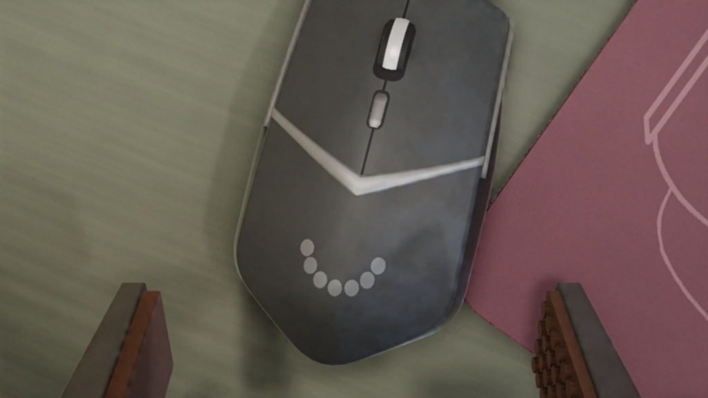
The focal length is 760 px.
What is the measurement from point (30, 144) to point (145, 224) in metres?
0.04

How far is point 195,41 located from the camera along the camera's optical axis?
0.718ft

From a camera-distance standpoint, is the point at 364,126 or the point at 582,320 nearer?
the point at 582,320

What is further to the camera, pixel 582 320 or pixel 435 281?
pixel 435 281

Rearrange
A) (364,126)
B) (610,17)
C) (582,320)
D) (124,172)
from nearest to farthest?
1. (582,320)
2. (364,126)
3. (610,17)
4. (124,172)

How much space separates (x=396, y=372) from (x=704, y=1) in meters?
0.13

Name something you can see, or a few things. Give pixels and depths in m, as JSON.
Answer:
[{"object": "dark grey computer mouse", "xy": [364, 153], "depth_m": 0.181}]

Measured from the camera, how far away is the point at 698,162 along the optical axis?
19.8cm

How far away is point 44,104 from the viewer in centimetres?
22.6

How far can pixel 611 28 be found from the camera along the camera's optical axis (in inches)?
7.99

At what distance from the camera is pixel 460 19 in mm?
189

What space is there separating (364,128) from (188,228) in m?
0.07

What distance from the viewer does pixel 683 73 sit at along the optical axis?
0.648 ft

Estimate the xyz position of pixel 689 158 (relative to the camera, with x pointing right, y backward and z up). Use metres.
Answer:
(0.088, -0.198, 0.011)

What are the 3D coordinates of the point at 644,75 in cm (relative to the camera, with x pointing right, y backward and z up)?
(7.7, -19.9, 3.2)

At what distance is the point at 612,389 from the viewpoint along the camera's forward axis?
12.0cm

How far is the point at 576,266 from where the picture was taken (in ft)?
0.67

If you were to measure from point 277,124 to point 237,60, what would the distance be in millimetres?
37
